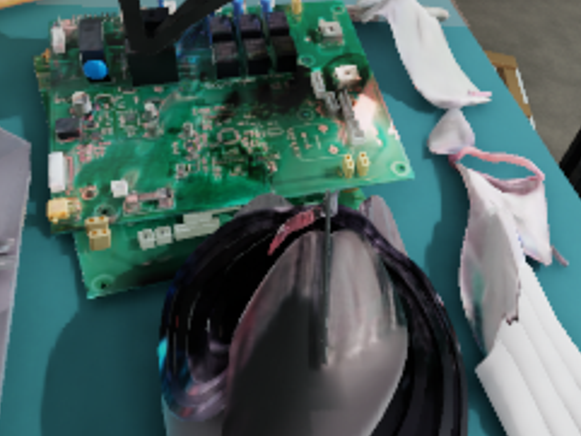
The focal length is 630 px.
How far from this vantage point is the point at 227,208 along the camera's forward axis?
1.221 ft

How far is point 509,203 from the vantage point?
0.408 m

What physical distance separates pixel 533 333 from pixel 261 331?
0.523ft

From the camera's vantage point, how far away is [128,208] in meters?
0.355

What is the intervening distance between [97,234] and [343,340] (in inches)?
5.84

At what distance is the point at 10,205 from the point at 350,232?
156mm

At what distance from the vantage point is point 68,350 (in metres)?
0.309

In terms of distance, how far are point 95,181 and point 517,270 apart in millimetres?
240

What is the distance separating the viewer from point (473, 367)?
1.087 ft

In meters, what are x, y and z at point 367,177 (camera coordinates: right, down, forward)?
(0.047, -0.025, 0.374)

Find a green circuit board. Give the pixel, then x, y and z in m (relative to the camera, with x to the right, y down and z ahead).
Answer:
(225, 145), at (-0.037, -0.044, 0.382)

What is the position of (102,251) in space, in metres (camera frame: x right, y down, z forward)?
(-0.096, 0.017, 0.343)

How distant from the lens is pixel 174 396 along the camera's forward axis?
0.257m

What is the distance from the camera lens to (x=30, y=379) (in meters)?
0.297

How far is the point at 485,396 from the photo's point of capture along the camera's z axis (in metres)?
0.321
